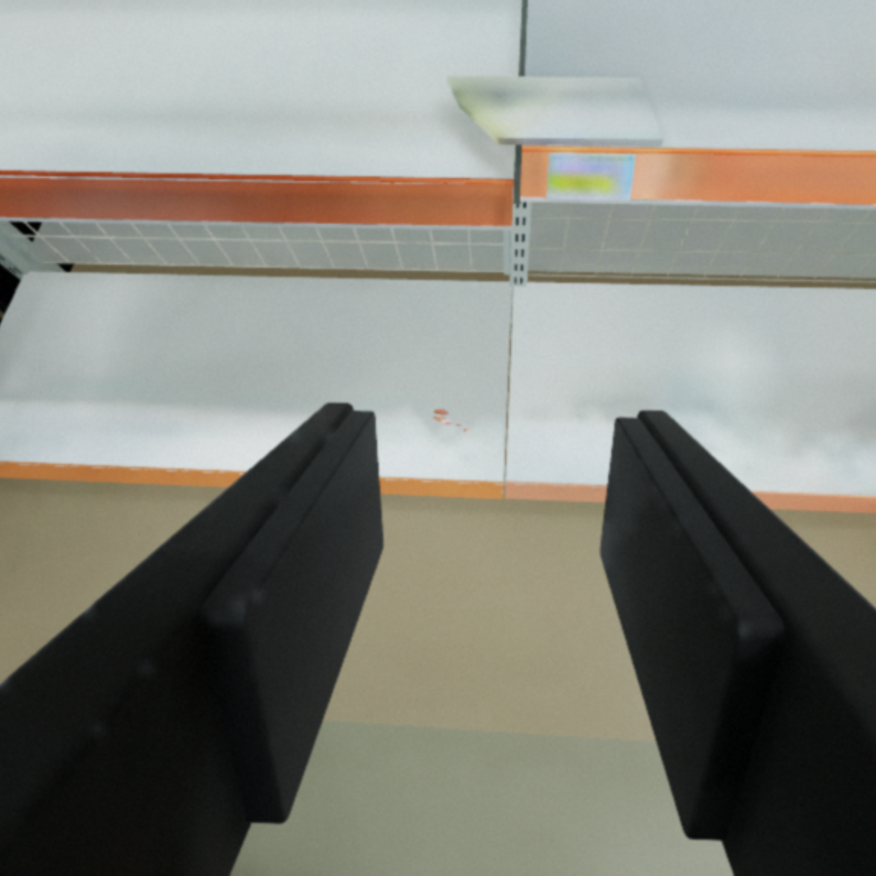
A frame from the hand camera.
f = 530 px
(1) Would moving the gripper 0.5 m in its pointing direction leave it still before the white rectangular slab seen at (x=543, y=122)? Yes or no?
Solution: No.
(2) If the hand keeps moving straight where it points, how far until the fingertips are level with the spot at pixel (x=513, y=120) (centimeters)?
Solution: Something like 32.7 cm.
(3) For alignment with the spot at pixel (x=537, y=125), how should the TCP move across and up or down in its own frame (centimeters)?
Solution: Aligning the claw with the spot at pixel (x=537, y=125) in the tool frame takes 2.5 cm to the right and 9.2 cm up.
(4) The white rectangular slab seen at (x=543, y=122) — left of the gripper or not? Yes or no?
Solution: No.
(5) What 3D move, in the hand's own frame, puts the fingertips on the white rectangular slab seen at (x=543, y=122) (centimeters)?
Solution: You'd move 2.9 cm to the right, 9.4 cm up and 32.6 cm forward.
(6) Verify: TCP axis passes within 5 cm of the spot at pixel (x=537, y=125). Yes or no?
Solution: No.
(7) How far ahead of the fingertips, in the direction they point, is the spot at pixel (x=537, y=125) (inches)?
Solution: I'd say 12.7 in.
